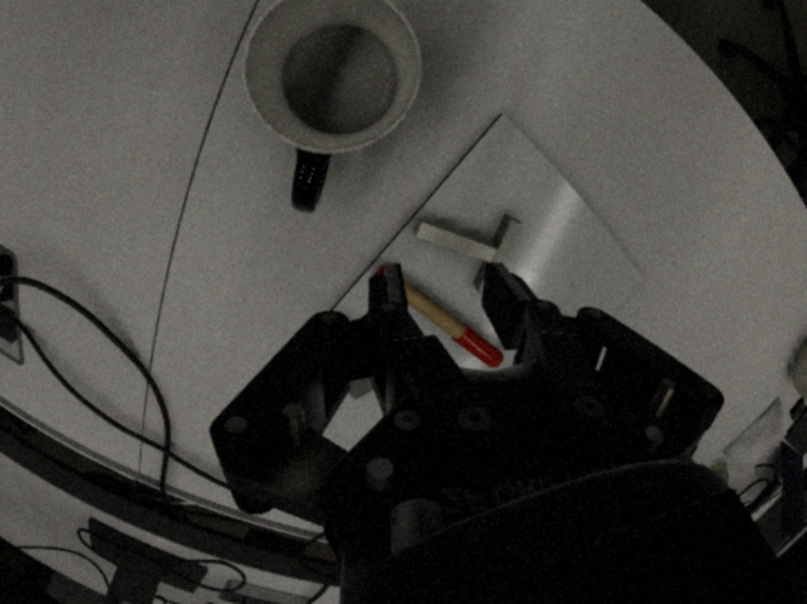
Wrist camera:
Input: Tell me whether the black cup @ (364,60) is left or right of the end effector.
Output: Looks like left.
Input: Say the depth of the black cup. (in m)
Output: Roughly 0.235 m.
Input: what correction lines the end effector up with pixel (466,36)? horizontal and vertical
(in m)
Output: 0.035 m right and 0.126 m up, then it's aligned.
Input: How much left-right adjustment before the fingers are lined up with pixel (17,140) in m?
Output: I'd say 0.343 m left.
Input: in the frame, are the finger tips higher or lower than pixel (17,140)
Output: The finger tips are lower in the frame.
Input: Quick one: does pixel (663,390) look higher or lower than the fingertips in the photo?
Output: Pixel (663,390) is lower in the photo.
